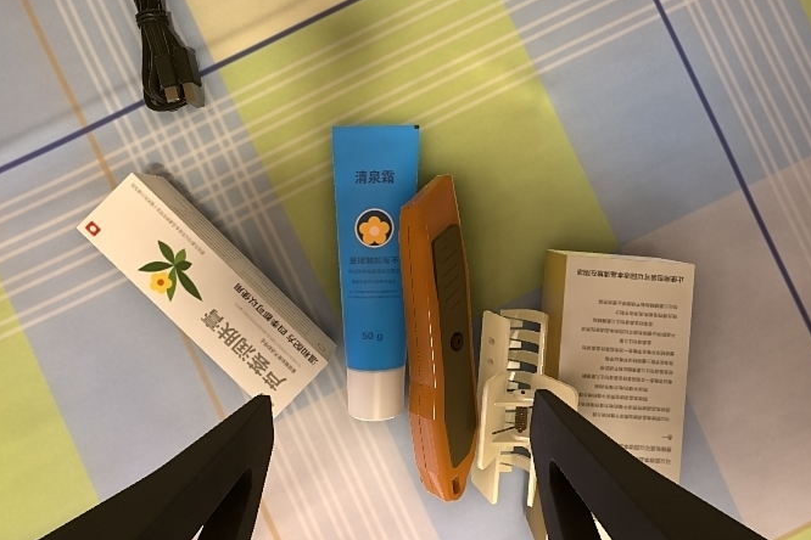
What's the physical length of the orange utility knife near (x=429, y=302), in centimeters? Return JSON.
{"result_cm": 14.5}

gripper aperture needed for the orange utility knife near (x=429, y=302), in centimeters? Return JSON.
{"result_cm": 3.2}

So how long's the white ointment carton near (x=124, y=224), in centimeters? Return JSON.
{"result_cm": 12.6}

Please tell me the depth of the blue cream tube near (x=364, y=254) as seen from the camera. Use centimeters. Return JSON.
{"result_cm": 22.0}

